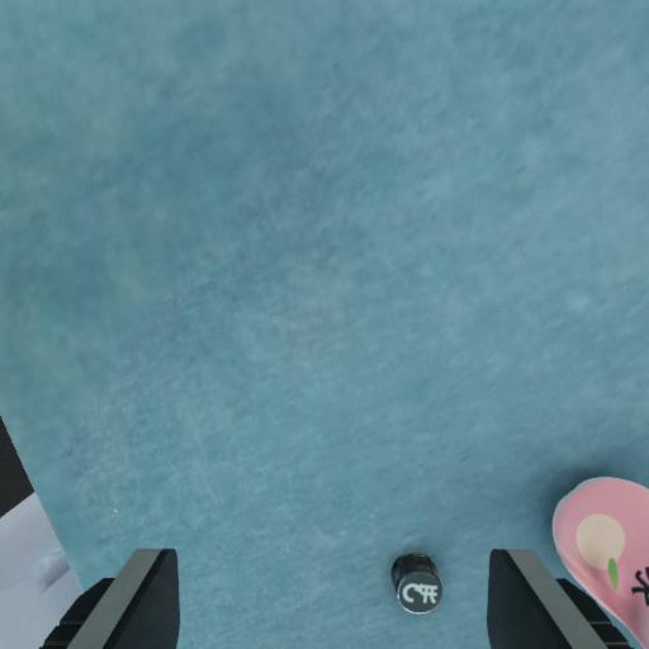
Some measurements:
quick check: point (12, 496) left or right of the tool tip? left
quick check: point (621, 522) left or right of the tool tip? right
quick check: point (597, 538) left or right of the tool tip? right
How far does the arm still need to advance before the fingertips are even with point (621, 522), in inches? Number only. 5
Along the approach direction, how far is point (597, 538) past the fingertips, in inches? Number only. 5
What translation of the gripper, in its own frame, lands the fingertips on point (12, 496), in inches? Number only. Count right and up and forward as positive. (-11, -6, 12)
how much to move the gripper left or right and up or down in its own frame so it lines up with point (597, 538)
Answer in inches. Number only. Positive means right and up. (6, -3)
